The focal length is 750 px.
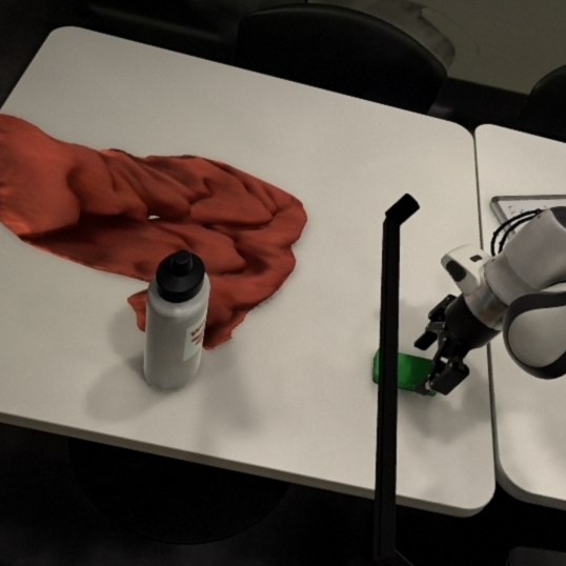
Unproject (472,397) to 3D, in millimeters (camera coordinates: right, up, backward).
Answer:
(296, -178, -1156)

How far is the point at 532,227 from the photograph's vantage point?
0.90 meters

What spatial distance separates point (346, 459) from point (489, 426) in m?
0.24

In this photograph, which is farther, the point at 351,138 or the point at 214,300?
the point at 351,138

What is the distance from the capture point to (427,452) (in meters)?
1.07

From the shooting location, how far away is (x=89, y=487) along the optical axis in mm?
1693

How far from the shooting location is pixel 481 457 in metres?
1.09

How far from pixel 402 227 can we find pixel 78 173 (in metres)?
0.58

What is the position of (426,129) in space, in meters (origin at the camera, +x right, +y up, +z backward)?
(0.306, 0.326, -1.598)

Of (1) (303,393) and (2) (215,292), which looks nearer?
(1) (303,393)

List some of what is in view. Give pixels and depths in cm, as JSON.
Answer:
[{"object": "water bottle", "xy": [184, 330], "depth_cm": 96.1}, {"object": "red cloth", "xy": [39, 195], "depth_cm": 122.0}]

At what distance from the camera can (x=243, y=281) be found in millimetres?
1210

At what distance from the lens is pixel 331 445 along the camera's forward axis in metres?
1.05

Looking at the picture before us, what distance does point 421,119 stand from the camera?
63.78 inches

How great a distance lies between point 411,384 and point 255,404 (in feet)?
0.79

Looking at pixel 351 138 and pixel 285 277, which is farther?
pixel 351 138

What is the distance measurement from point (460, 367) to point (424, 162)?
24.72 inches

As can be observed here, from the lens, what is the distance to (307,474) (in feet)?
3.33
